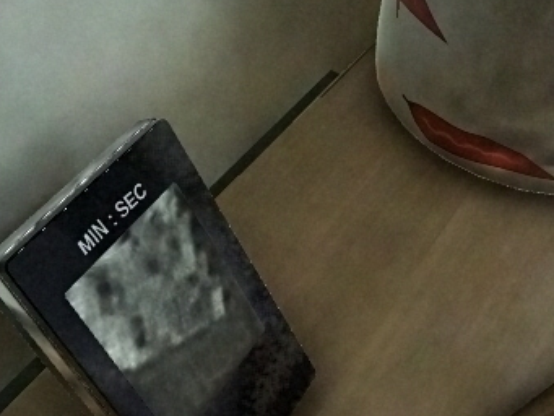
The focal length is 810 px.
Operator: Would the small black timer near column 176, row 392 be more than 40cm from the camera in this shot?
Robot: no
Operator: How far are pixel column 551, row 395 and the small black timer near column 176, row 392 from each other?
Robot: 11.5cm
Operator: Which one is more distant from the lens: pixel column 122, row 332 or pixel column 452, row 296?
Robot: pixel column 452, row 296
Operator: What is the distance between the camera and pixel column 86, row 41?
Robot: 19.6cm
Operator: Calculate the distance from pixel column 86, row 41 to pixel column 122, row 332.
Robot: 7.0cm
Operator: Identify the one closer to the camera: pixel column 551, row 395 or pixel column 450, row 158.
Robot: pixel column 551, row 395
